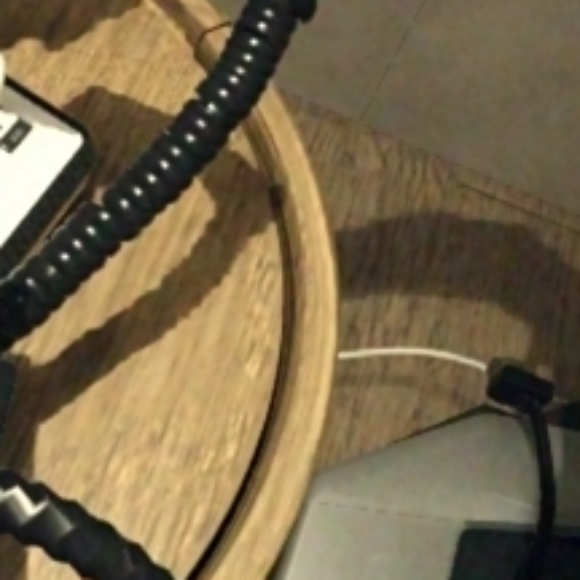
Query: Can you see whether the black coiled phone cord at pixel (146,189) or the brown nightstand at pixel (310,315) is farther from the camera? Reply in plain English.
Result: The brown nightstand is deeper.
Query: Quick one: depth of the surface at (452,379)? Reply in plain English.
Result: 1054 mm, roughly.
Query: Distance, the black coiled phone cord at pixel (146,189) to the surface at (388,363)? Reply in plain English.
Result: It's about 792 mm.
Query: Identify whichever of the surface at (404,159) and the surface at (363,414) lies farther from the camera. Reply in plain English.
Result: My answer is the surface at (404,159).
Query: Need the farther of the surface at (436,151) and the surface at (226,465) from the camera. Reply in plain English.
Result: The surface at (436,151) is farther.
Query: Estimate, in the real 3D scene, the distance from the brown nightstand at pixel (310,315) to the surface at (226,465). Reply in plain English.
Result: My estimate is 61 mm.
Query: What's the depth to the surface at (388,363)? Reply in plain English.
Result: It's roughly 1042 mm from the lens.
